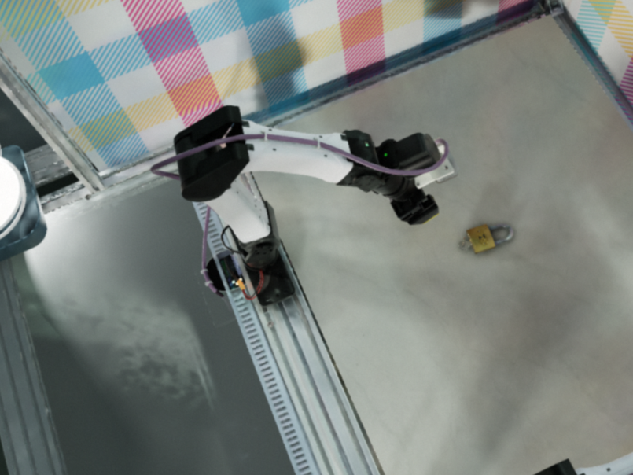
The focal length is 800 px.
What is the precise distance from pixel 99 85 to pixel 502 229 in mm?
773

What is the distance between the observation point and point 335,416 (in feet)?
4.550

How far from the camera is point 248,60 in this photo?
1509mm

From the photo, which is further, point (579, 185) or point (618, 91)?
point (618, 91)

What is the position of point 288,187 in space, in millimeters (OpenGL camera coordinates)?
(-55, 98, -1572)

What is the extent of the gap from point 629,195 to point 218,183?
0.798m

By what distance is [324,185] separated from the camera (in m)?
1.564

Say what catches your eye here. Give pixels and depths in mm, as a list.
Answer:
- brass padlock (480, 235): 1464 mm

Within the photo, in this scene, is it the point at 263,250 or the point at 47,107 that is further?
the point at 47,107

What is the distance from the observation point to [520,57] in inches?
63.95

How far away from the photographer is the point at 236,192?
122.1cm

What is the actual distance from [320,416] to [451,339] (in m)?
0.268

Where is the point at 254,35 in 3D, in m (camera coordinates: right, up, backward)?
(-0.113, 0.366, -1.455)

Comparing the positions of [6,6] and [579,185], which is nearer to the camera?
[6,6]

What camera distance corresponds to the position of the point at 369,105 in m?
1.622

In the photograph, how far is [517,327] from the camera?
1408 millimetres

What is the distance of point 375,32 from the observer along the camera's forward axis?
158.6 cm

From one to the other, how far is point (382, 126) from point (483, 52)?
0.879ft
